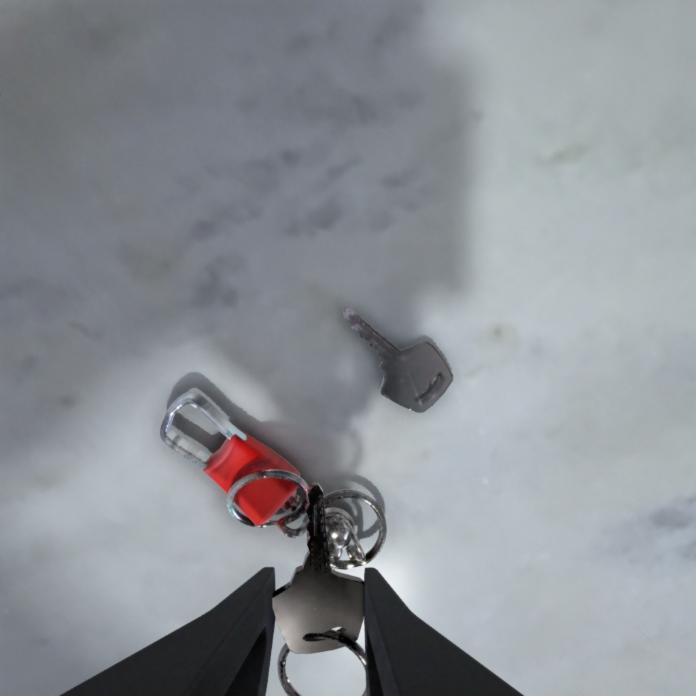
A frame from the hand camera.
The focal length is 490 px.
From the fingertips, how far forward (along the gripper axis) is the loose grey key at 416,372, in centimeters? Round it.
About 5cm.
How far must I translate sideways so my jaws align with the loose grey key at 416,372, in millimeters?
Right: 31mm.
